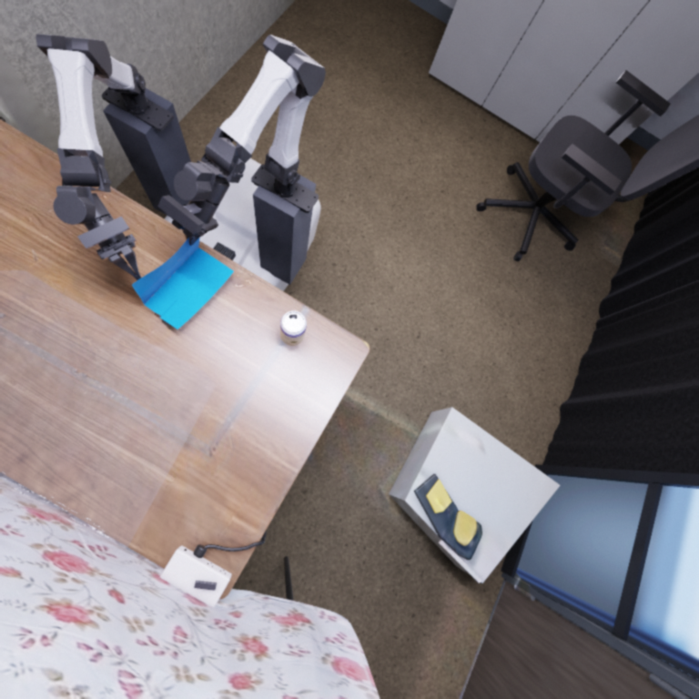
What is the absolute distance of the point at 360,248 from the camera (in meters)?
2.153

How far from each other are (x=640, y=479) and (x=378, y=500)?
3.400 feet

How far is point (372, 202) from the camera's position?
2238 millimetres

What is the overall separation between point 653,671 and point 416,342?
143.8 centimetres

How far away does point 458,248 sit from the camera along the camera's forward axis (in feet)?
7.410

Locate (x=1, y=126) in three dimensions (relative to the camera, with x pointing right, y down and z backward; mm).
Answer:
(-968, -619, -1094)

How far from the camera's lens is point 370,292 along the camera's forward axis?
6.888 feet

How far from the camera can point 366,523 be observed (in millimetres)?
1812

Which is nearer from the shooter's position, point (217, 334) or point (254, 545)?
point (254, 545)

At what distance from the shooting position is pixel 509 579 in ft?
5.899

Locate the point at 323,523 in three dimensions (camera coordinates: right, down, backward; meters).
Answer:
(-0.117, 0.789, -1.781)

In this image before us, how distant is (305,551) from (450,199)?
203.9 cm

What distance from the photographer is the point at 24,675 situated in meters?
0.430

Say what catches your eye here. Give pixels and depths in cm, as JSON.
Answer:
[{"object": "white power strip", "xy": [183, 568], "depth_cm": 87.3}, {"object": "white box", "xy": [447, 468], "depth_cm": 167.9}, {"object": "blue folded card", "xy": [191, 275], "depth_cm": 107.1}]

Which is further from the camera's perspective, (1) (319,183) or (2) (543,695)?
(1) (319,183)

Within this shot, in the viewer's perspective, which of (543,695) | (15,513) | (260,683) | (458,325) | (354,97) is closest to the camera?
(260,683)

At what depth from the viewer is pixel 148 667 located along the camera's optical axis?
0.549 meters

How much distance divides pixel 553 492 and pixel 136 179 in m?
2.521
